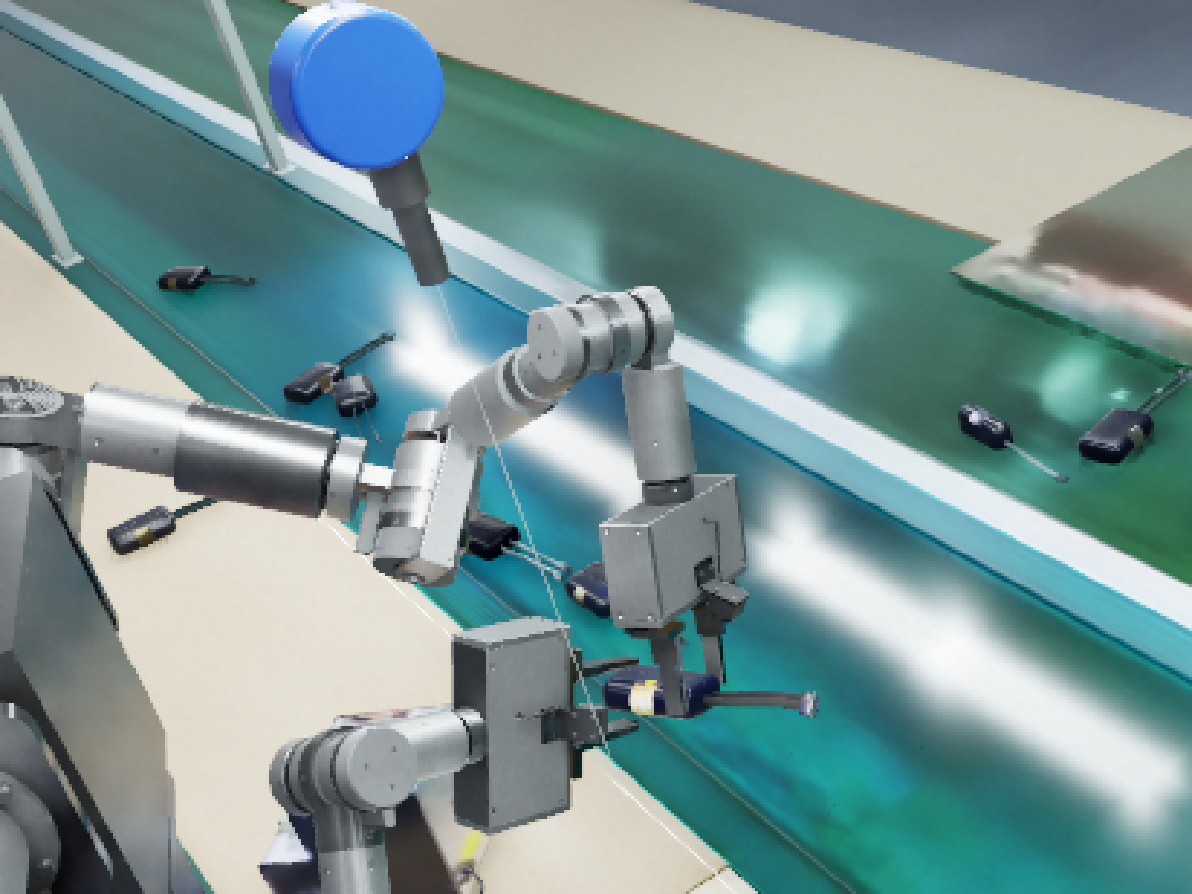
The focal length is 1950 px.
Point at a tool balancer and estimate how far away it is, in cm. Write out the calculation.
Location: (371, 102)
Edges: (271, 57), (439, 113)
Span in the image = sqrt((439 - 271)^2 + (113 - 57)^2) = 177 px
Real span ≈ 7.2 cm
Distance from the camera = focal length * real span / span in the image = 1950 * 7.2 / 177 = 79.3 cm
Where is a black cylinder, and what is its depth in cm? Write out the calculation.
Location: (412, 221)
Edges: (393, 164), (439, 288)
Span in the image = sqrt((439 - 393)^2 + (288 - 164)^2) = 132 px
Real span ≈ 6.1 cm
Distance from the camera = focal length * real span / span in the image = 1950 * 6.1 / 132 = 90.1 cm
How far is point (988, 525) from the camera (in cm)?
220.9
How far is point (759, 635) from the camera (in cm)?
214.2
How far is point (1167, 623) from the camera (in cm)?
197.5
